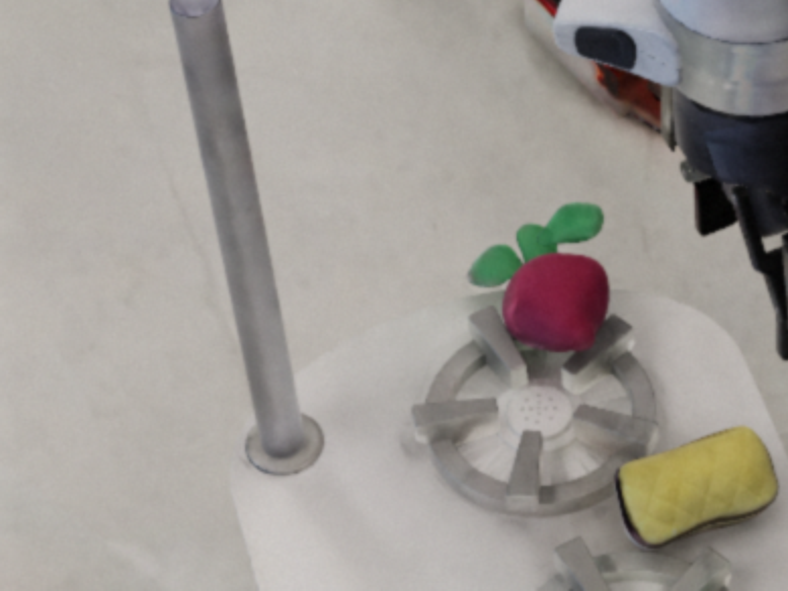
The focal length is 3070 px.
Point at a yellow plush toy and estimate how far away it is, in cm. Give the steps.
Position in the image: (695, 480)
Opposite edges: (620, 513), (771, 463)
Size in the image = √((771 - 620)² + (513 - 463)²) = 159 px
Physical size ≈ 8.7 cm
Depth = focal length · physical size / size in the image = 3070 · 8.7 / 159 = 168.0 cm
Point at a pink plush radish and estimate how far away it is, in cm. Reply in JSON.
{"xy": [552, 296], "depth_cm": 171.8}
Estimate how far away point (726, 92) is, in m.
1.36
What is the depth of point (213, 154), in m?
1.53
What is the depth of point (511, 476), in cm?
167.9
